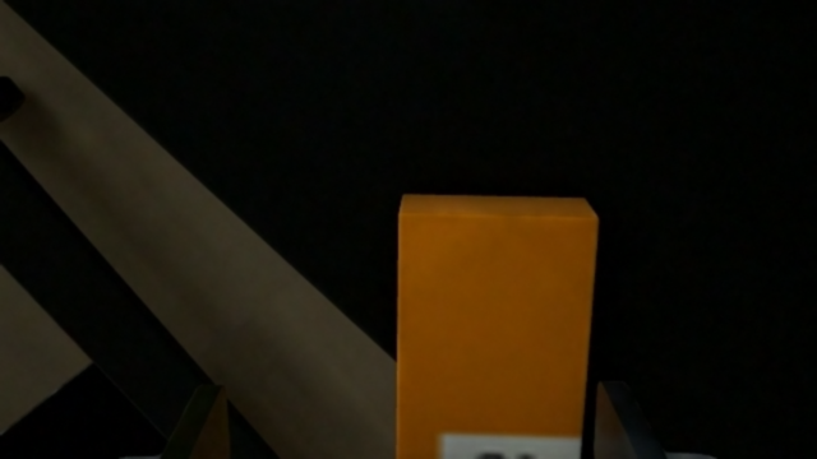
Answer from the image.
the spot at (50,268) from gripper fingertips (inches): 17
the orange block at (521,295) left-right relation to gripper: right
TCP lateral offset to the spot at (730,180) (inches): right by 4
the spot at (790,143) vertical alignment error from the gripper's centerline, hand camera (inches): up by 2
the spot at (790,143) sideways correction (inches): right by 4
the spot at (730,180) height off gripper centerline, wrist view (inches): up by 2
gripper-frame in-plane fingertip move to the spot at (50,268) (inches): left by 10 and down by 3
